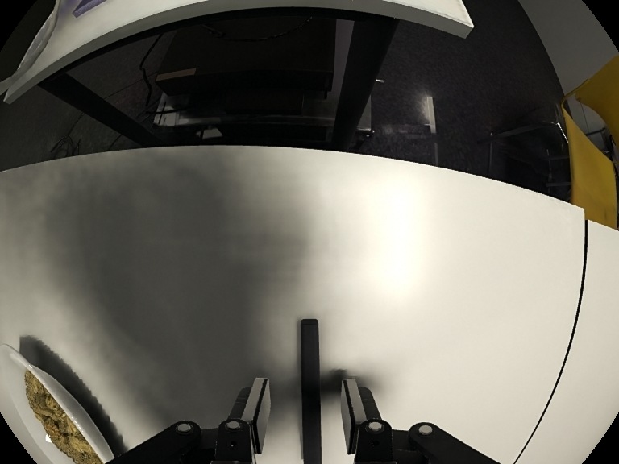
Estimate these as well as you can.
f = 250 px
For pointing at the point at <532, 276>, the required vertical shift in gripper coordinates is up.
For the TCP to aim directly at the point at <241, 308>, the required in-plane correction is 3.5cm left and 4.4cm up.
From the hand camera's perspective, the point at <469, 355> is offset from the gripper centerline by 0.5cm up.
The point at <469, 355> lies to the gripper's right.
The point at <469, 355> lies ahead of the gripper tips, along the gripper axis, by 1.1cm.
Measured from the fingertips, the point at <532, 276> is 17.1cm away.
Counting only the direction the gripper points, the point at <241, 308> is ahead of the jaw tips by 1.2cm.
